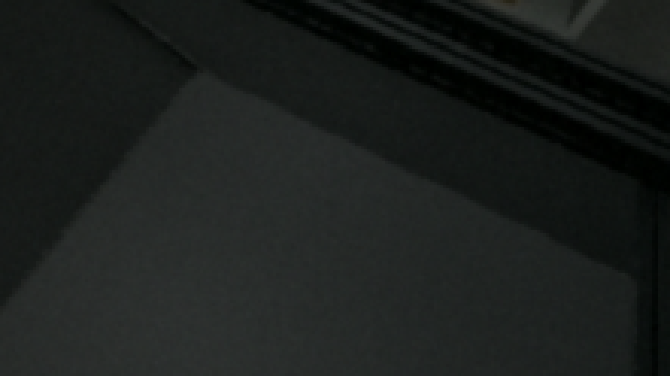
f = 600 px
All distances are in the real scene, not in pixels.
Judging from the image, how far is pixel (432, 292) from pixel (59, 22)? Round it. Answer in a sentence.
It's about 33 centimetres.
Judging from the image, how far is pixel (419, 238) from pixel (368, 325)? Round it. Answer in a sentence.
It's about 6 centimetres.
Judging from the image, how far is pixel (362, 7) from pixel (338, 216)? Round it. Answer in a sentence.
It's about 26 centimetres.
